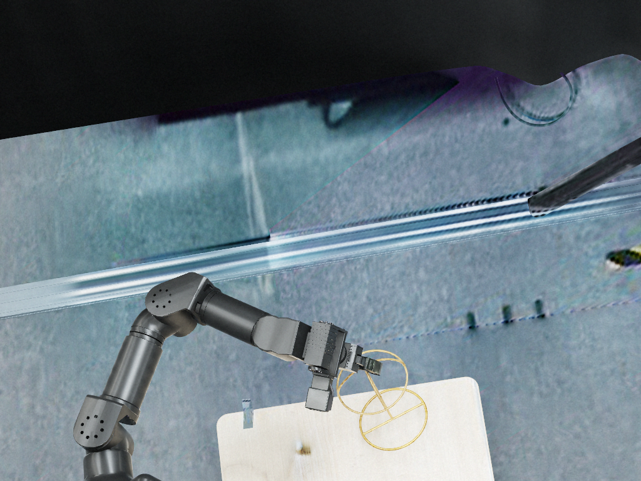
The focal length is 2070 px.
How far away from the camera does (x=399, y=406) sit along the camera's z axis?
15.370 ft

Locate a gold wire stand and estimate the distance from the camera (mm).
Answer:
(383, 404), 4410 mm

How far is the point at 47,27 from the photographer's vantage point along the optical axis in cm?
532.4

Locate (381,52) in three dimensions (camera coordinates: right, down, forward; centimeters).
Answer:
(16.6, -51.1, 563.6)

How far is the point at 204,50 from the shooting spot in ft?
18.10

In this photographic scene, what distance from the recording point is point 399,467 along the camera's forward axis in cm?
462.3

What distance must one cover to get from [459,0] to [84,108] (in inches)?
42.78

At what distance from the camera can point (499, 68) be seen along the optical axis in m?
5.72

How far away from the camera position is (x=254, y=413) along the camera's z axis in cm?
471.5

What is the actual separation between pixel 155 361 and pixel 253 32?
1422mm

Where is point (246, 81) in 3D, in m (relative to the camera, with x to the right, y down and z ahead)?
(-0.204, -0.436, 5.690)

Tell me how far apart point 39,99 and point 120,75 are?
244 millimetres

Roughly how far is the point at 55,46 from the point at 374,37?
85.2 centimetres

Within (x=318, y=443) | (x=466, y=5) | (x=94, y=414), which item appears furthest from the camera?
(x=466, y=5)

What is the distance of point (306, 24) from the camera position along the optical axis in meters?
5.46

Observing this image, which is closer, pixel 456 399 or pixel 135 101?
pixel 456 399

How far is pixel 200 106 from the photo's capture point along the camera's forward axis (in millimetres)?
5785

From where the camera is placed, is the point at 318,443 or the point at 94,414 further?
the point at 318,443
